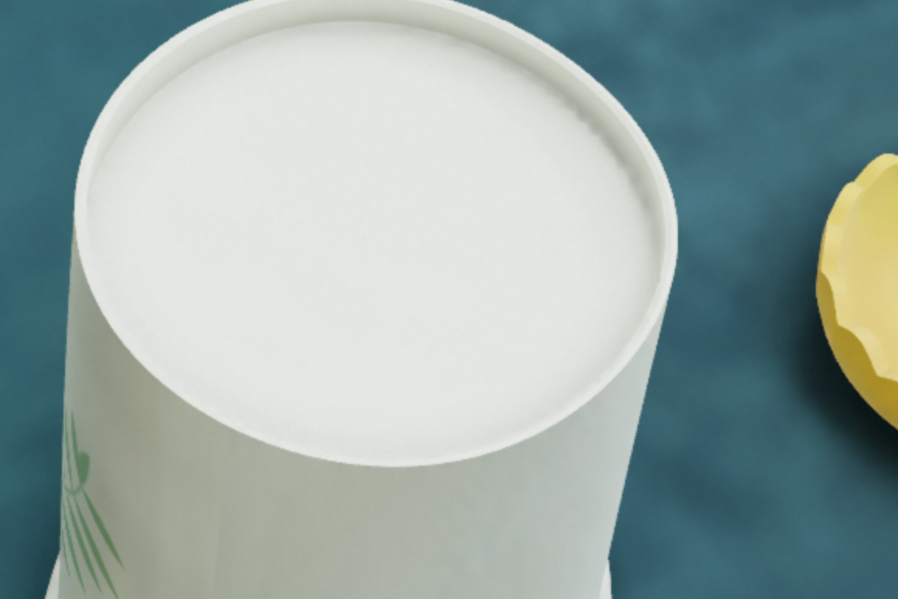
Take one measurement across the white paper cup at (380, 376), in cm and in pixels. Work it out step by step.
Actual span ≈ 5.1 cm
Edges: (66, 348), (643, 401)
Apparent span = √((643 − 66)² + (401 − 348)²) = 579 px
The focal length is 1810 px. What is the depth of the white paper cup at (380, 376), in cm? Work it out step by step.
Distance from the camera = focal length × actual span / apparent span = 1810 × 5.1 / 579 = 15.9 cm
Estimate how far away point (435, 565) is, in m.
0.156
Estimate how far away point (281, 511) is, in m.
0.149
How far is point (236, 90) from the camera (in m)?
0.173
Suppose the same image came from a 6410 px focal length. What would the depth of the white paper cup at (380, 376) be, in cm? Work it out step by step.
Distance from the camera = focal length × actual span / apparent span = 6410 × 5.1 / 579 = 56.5 cm
